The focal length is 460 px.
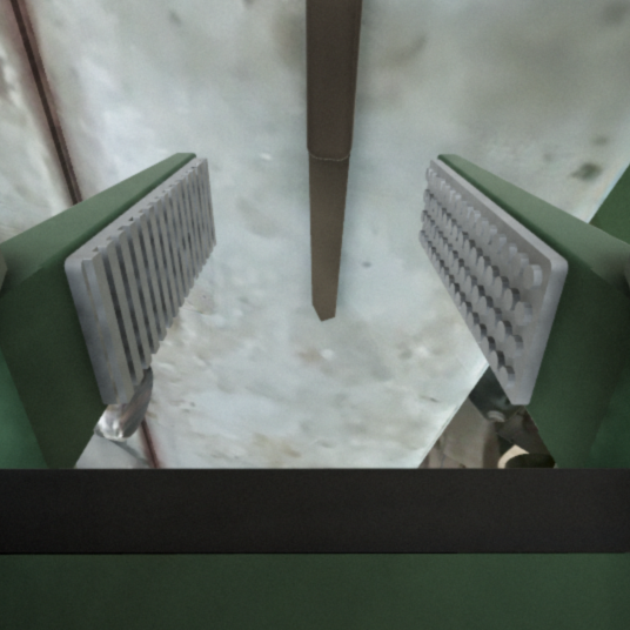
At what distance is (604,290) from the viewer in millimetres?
47

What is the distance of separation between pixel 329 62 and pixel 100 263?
0.093m

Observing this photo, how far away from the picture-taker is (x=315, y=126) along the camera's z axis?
0.134m

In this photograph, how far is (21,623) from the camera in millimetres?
18

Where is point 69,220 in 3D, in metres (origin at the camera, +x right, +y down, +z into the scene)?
(-0.034, -0.013, 0.065)

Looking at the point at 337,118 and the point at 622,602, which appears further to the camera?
the point at 337,118

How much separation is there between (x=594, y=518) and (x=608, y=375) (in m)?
0.029

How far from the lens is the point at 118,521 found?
0.023 meters

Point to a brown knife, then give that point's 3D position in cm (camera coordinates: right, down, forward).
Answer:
[329,186], at (0.5, -4.2, 15.3)

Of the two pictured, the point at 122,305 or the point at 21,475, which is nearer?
the point at 21,475

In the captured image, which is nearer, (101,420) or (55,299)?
(55,299)

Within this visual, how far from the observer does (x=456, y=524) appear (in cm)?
2.2

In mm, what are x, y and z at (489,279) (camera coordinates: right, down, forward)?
(27, -5, 71)

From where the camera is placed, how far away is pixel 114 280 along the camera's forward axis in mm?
61

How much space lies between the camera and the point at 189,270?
0.097m

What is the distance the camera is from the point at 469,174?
0.303ft

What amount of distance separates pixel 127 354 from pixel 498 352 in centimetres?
5.4
